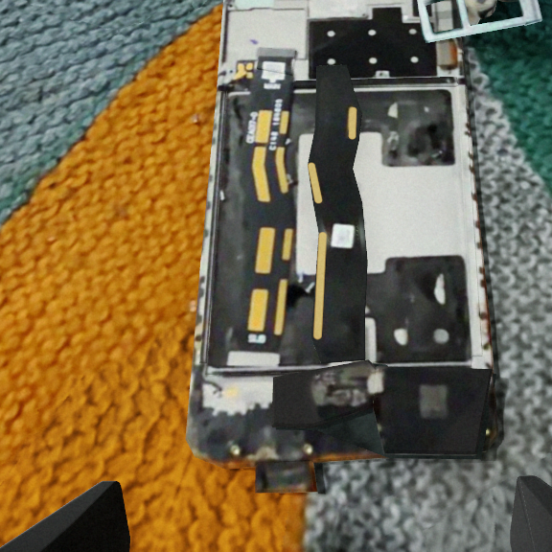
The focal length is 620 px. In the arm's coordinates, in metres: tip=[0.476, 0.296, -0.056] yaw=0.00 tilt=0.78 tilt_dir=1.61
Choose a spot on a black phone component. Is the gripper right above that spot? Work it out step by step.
Black phone component: at (356, 413)
Going straight down, the gripper lands at: (331, 512)
Gap right in the picture ~ 0.006 m
Gap up in the picture ~ 0.020 m
Picture right, in the arm's axes = (cos(yaw), sin(yaw)) = (cos(0.00), sin(0.00)) = (1.000, 0.000)
Picture up, in the arm's axes = (-sin(yaw), cos(yaw)) = (0.000, 1.000)
Move = gap right * picture right + gap up * picture up = 0.006 * (1.000, 0.000) + 0.020 * (0.000, 1.000) = (0.006, 0.020) m
New position = tip + move = (0.476, 0.296) + (0.006, 0.020) = (0.482, 0.316) m
Distance to move = sqrt(0.006**2 + 0.020**2) = 0.021 m
Lined up (within 0.02 m)? 0.021 >= 0.02, so no
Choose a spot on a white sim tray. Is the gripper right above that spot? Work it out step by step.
White sim tray: at (529, 7)
Going straight down, the gripper lands at: (331, 512)
Gap right in the picture ~ 0.057 m
Gap up in the picture ~ 0.133 m
Picture right, in the arm's axes = (cos(yaw), sin(yaw)) = (cos(0.00), sin(0.00)) = (1.000, 0.000)
Picture up, in the arm's axes = (-sin(yaw), cos(yaw)) = (0.000, 1.000)
Move = gap right * picture right + gap up * picture up = 0.057 * (1.000, 0.000) + 0.133 * (0.000, 1.000) = (0.057, 0.133) m
New position = tip + move = (0.476, 0.296) + (0.057, 0.133) = (0.533, 0.429) m
Distance to move = sqrt(0.057**2 + 0.133**2) = 0.145 m
Lined up (within 0.02 m)? 0.145 >= 0.02, so no
